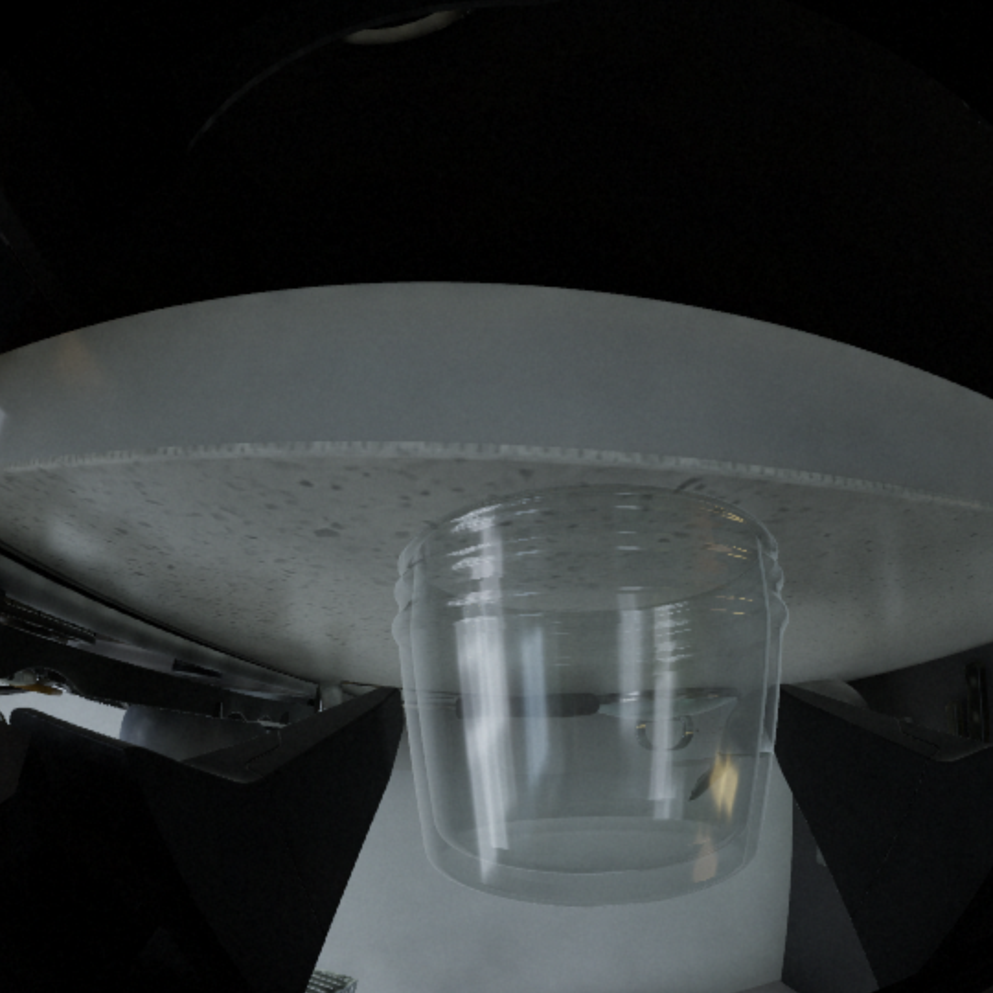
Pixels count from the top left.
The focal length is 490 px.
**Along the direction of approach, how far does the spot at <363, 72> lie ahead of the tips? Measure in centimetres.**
Roughly 5 cm ahead of the tips.

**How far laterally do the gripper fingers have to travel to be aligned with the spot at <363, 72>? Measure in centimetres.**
8 cm left, roughly.

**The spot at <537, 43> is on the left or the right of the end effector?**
I'm going with left.

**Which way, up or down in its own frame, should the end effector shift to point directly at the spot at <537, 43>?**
It's up.

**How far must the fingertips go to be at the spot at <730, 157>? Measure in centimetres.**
It measures 23 cm.

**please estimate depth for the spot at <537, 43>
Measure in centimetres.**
Close to 11 cm.

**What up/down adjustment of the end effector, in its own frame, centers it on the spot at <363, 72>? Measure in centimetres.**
Estimate: 22 cm up.

